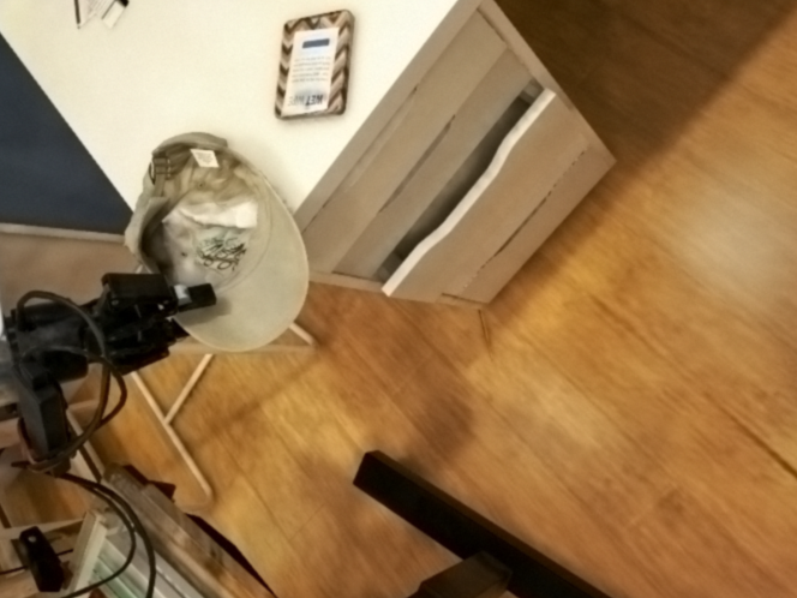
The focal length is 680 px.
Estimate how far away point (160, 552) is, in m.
0.75
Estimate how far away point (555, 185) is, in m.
1.11
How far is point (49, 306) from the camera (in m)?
0.59
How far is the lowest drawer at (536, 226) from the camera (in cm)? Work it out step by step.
Real size ≈ 32.4 cm
Edges: (472, 300), (599, 156)
Size in the image = sqrt((599 - 472)^2 + (300 - 156)^2) = 192 px
Distance from the camera = focal length * real size / size in the image = 680 * 32.4 / 192 = 114.8 cm
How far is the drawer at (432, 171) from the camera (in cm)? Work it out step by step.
Real size ≈ 32.3 cm
Edges: (352, 274), (520, 61)
Size in the image = sqrt((520 - 352)^2 + (274 - 61)^2) = 271 px
Distance from the camera = focal length * real size / size in the image = 680 * 32.3 / 271 = 81.0 cm
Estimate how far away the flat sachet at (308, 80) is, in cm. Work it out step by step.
Real size ≈ 8.3 cm
Edges: (304, 112), (316, 30)
Size in the image = sqrt((316 - 304)^2 + (112 - 30)^2) = 83 px
Distance from the camera = focal length * real size / size in the image = 680 * 8.3 / 83 = 68.0 cm
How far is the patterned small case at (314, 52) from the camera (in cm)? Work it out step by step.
Real size ≈ 10.5 cm
Edges: (308, 118), (319, 14)
Size in the image = sqrt((319 - 308)^2 + (118 - 14)^2) = 105 px
Distance from the camera = focal length * real size / size in the image = 680 * 10.5 / 105 = 68.0 cm
